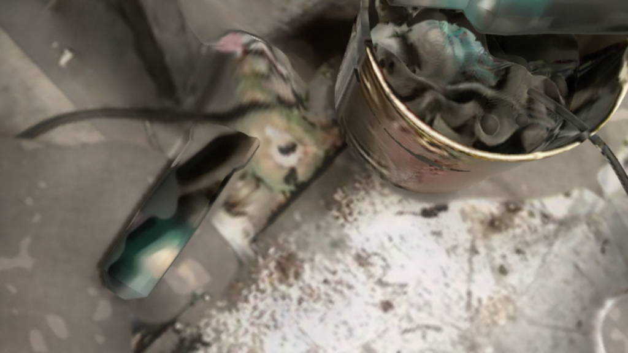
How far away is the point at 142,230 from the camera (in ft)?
2.265

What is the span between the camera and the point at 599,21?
21.80 inches

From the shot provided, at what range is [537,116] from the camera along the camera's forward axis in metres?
0.642

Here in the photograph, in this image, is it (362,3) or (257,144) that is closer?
(362,3)

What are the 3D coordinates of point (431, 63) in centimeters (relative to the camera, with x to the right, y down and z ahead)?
(10.8, -10.4, 62.4)

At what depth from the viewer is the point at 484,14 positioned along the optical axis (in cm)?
54.1

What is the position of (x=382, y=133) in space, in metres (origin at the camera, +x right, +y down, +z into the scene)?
(0.067, -0.042, 0.662)

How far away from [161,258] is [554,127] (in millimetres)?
408

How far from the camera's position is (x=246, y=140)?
71.7cm

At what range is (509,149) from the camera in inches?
24.57

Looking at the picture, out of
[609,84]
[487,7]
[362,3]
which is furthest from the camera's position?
[609,84]

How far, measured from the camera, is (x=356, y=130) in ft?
2.403

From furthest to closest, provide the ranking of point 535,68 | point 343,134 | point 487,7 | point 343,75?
1. point 343,134
2. point 343,75
3. point 535,68
4. point 487,7

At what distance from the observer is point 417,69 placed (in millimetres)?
641

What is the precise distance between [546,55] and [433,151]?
0.157m

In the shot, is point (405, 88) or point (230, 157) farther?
point (230, 157)

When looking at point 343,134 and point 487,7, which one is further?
point 343,134

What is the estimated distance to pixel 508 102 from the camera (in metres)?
0.630

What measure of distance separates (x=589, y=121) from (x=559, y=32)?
0.095 metres

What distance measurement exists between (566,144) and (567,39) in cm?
13.3

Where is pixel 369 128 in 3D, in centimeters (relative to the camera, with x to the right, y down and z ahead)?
(5.6, -4.9, 68.6)

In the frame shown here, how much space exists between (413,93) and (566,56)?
17.3 cm

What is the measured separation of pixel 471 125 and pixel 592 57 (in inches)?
6.08
